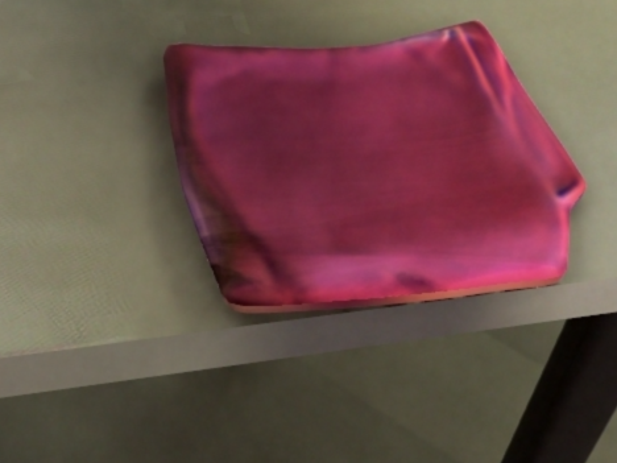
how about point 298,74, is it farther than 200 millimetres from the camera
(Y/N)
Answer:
Y
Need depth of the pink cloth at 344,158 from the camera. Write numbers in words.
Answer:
three hundred ninety-nine millimetres
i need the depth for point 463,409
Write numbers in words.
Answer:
one thousand two hundred millimetres
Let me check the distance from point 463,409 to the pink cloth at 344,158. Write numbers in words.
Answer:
eight hundred sixty millimetres
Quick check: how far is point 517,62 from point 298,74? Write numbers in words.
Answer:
one hundred thirteen millimetres
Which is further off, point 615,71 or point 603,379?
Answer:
point 603,379
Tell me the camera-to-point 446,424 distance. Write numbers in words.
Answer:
one thousand one hundred eighty-six millimetres
